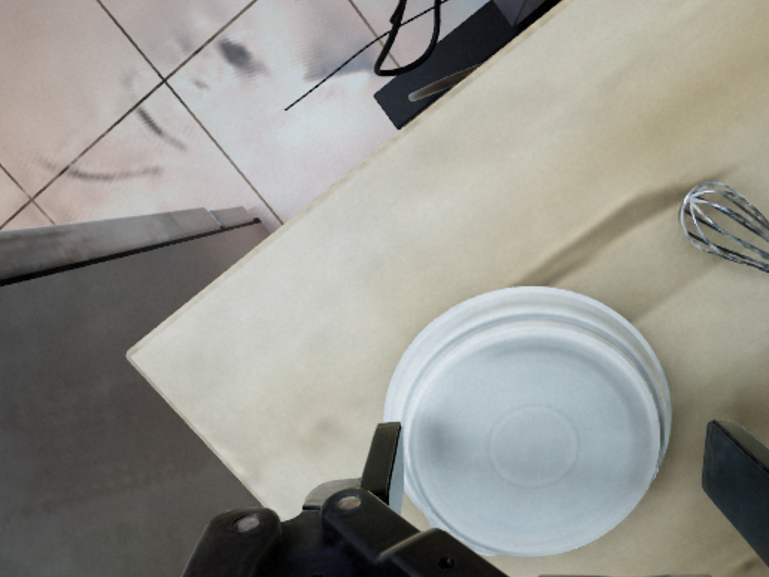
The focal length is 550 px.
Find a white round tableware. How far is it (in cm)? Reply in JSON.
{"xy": [486, 452], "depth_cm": 17.2}
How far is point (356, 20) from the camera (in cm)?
98.4
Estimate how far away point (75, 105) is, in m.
1.025
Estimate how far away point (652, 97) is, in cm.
16.2
